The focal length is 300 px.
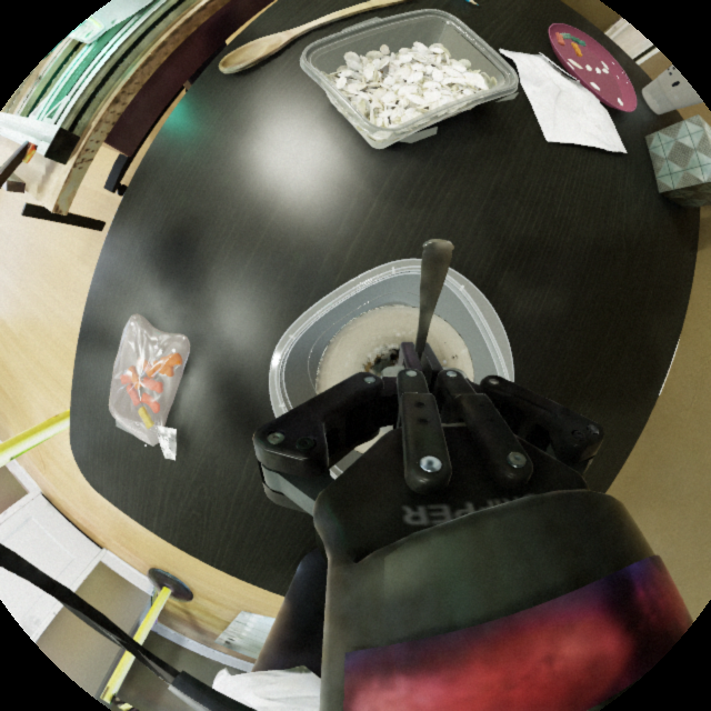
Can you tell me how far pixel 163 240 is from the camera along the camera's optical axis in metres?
0.25

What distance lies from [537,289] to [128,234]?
1.489 ft

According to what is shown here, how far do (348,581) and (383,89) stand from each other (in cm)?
34.8

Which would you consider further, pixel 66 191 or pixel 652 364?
pixel 652 364

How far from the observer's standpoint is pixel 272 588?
339 mm

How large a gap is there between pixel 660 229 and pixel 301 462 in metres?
0.56

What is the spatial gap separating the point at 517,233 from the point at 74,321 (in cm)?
162.1

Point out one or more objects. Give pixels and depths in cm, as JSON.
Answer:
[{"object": "wooden spoon", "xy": [249, 57], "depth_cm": 20.5}, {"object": "metal spoon", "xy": [433, 283], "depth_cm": 12.3}, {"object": "white napkin", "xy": [558, 113], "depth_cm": 22.4}]

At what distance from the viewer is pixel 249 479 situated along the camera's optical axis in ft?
0.99

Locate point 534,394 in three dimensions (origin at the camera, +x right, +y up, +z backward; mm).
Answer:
(75, -16, -107)

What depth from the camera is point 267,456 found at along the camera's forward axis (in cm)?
8.0

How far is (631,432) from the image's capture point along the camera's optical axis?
0.31 meters

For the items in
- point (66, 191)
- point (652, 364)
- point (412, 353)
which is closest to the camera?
point (412, 353)

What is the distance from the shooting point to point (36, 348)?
3.121 feet

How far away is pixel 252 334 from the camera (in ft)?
0.89

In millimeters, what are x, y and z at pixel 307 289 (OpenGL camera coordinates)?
(-44, 61, -265)

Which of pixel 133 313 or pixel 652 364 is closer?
pixel 133 313

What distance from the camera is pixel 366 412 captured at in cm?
11.8
